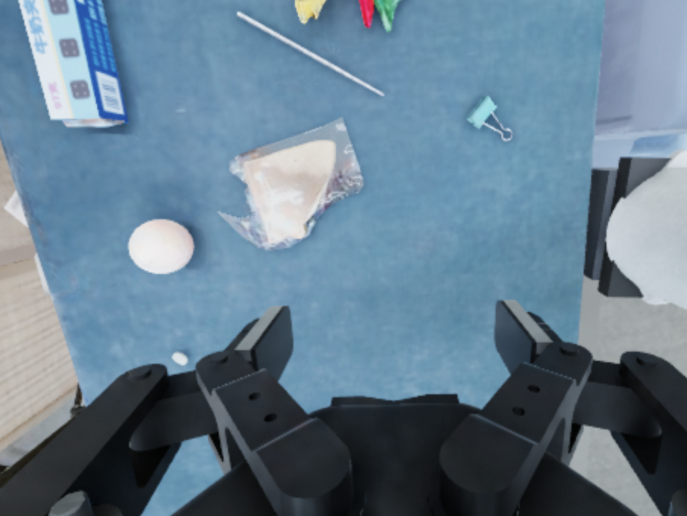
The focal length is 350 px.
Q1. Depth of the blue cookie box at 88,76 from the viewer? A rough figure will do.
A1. Around 40 centimetres.

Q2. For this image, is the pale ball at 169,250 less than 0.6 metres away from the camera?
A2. yep

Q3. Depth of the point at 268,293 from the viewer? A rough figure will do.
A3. Its depth is about 48 centimetres.

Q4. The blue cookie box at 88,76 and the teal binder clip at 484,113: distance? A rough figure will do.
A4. About 42 centimetres apart.

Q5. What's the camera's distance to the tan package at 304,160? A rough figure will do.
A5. Depth: 41 centimetres.

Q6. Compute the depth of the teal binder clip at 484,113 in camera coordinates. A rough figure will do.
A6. Roughly 37 centimetres from the viewpoint.

